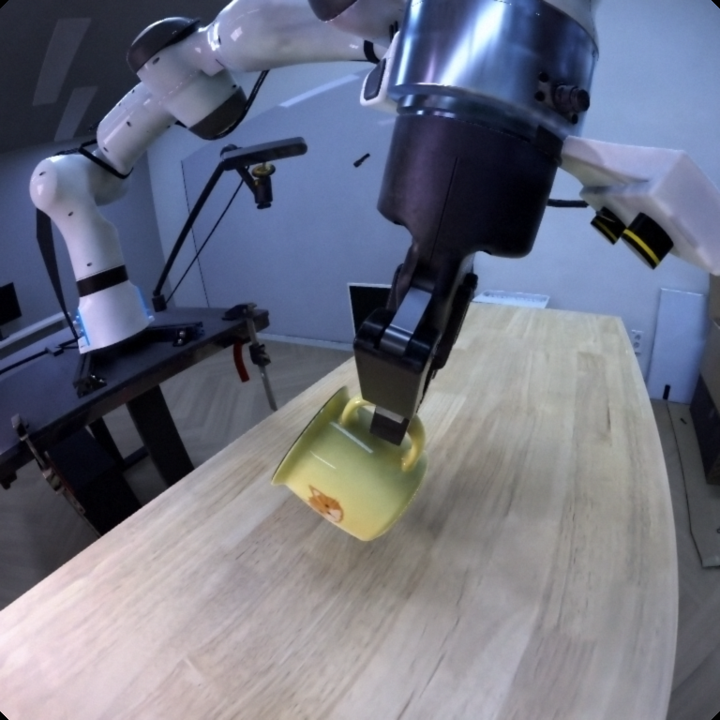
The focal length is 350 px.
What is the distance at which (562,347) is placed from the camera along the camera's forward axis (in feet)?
1.854

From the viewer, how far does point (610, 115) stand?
3.369 ft

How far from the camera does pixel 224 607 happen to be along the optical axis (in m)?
0.212

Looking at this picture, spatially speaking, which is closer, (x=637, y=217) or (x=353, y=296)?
(x=637, y=217)

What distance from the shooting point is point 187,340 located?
62.0cm

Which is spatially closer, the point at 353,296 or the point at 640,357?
the point at 640,357

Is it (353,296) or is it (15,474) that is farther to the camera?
(353,296)

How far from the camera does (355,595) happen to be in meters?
0.221

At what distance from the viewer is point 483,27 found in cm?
7.1

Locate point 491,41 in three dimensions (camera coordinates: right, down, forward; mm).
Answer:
(43, -103, 73)

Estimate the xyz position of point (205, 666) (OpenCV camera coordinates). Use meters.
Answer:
(-0.111, 0.220, 0.162)

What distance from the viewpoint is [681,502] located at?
80.5cm

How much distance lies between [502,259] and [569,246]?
0.374 meters

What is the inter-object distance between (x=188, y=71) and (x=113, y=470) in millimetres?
1147

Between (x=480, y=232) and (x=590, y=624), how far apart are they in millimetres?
264

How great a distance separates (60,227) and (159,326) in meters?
0.307

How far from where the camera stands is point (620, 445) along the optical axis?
1.022ft

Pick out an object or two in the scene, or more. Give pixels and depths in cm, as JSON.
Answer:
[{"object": "yellow cup", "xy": [361, 474], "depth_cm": 21.3}, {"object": "flattened carton", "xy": [698, 496], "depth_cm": 77.7}]
